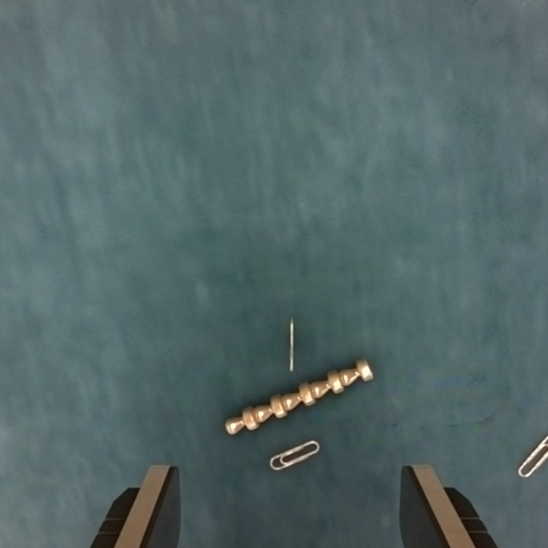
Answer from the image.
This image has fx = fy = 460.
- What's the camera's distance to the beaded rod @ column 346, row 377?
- 23.6 cm
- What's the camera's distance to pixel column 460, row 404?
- 24.9 cm
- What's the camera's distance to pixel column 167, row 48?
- 21.1 cm
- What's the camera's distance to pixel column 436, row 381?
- 24.7 cm
